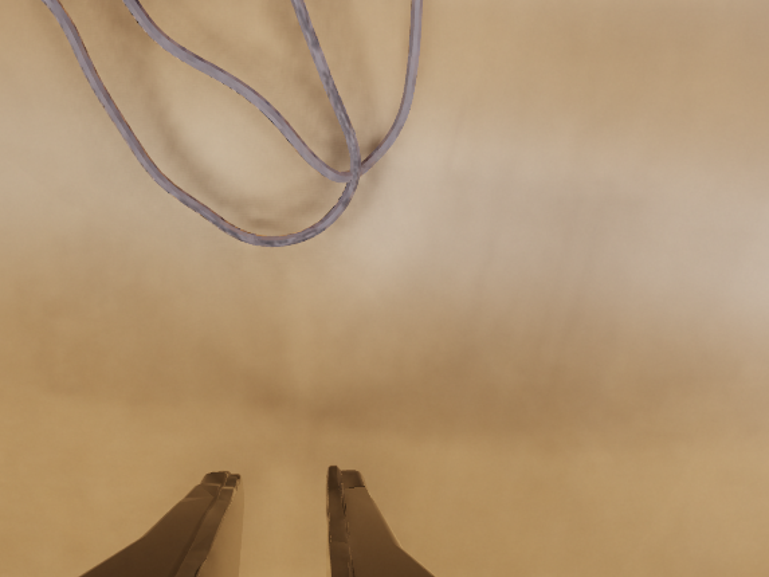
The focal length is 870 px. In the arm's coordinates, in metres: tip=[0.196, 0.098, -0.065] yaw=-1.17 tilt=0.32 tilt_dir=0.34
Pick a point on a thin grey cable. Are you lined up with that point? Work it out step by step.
Thin grey cable: pixel (223, 78)
Where the gripper would land: (304, 376)
Offset right in the picture ≈ -0.009 m
Offset up in the picture ≈ 0.058 m
Picture right, in the arm's axes = (cos(yaw), sin(yaw)) = (cos(-1.17), sin(-1.17)) = (0.390, -0.921)
Picture up, in the arm's axes = (-sin(yaw), cos(yaw)) = (0.921, 0.390)
Move = offset right × picture right + offset up × picture up = -0.009 × (0.390, -0.921) + 0.058 × (0.921, 0.390) = (0.050, 0.031) m
Target = tip + move = (0.196, 0.098) + (0.050, 0.031) = (0.246, 0.129) m
Length of the move = √(0.050² + 0.031²) = 0.059 m
Lined up (within 0.02 m)? 0.059 ≥ 0.02, so no
